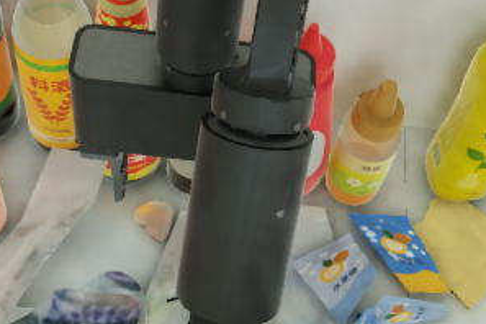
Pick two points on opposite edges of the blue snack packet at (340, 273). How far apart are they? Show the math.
True span ≈ 5.1 cm
Opposite edges: (320, 248), (360, 297)
Span in the image = √((360 - 320)² + (297 - 248)²) = 63 px
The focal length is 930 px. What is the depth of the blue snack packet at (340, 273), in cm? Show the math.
Distance = focal length × true span / span in the image = 930 × 5.1 / 63 = 75.3 cm
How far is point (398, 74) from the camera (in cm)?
78.4
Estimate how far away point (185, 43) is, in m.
0.507
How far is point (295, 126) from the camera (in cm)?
46.2
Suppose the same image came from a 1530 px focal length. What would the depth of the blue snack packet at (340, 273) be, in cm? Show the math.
Distance = focal length × true span / span in the image = 1530 × 5.1 / 63 = 123.9 cm
